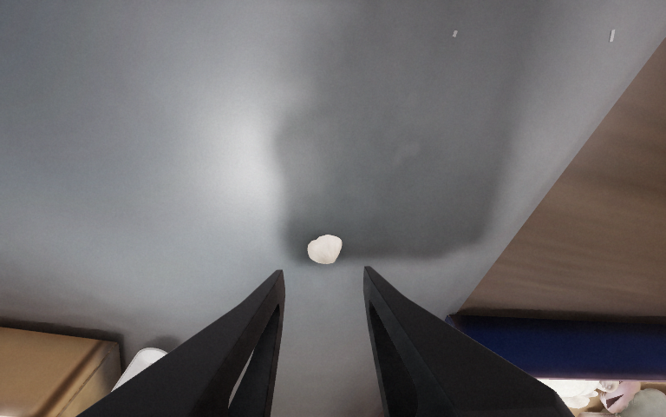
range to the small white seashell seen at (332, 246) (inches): 5
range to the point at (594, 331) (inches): 7
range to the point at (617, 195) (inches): 5
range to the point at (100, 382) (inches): 6
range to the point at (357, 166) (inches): 5
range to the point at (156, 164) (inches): 4
